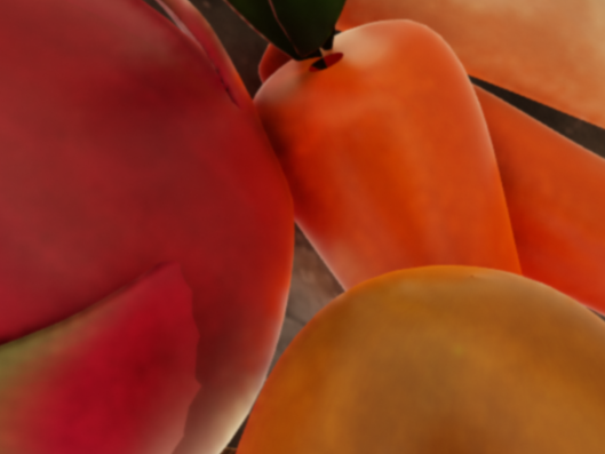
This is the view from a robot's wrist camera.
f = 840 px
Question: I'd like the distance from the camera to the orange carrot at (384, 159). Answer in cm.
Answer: 11.6cm or so.

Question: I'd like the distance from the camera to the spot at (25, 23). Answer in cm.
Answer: 9.7cm or so.

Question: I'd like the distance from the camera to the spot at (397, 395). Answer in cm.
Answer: 7.1cm or so.

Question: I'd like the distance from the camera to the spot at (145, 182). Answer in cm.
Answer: 9.6cm or so.

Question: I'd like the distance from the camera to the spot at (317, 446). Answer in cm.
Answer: 7.4cm or so.

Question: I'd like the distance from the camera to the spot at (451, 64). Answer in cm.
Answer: 12.0cm or so.

